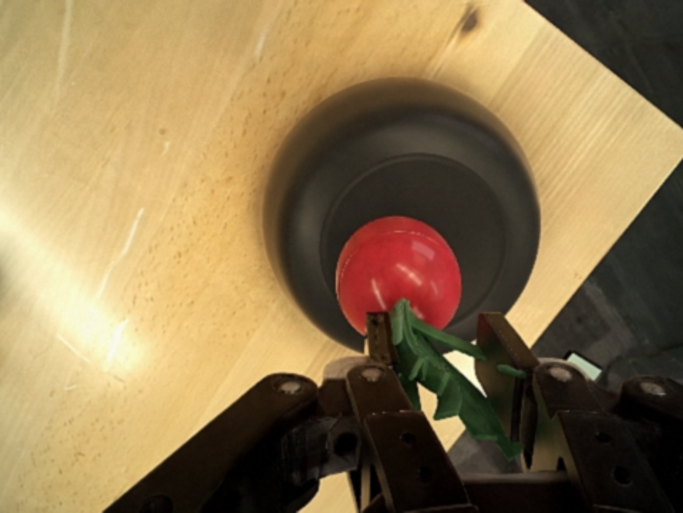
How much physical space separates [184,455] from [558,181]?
0.950 feet

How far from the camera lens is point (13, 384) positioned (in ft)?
1.14

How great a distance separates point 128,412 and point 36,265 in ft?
0.38

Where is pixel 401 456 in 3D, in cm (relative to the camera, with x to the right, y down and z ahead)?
(1.0, 3.3, 8.4)

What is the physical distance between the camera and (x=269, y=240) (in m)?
0.28

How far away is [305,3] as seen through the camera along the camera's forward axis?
0.932ft

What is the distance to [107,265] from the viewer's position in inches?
12.80

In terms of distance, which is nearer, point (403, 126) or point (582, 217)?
point (403, 126)

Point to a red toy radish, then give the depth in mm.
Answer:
(427, 272), 187 mm

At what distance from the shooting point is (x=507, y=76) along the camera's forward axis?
297 millimetres

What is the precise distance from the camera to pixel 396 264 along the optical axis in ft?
0.61

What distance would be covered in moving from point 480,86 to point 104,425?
331 mm

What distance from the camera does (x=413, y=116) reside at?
0.805 feet

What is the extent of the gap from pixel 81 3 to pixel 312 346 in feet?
0.79

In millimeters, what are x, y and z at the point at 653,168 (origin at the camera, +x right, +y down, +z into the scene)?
(196, -55, 314)

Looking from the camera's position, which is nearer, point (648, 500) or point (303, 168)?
point (648, 500)

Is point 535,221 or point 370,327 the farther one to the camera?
point 535,221

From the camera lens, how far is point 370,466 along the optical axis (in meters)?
0.09
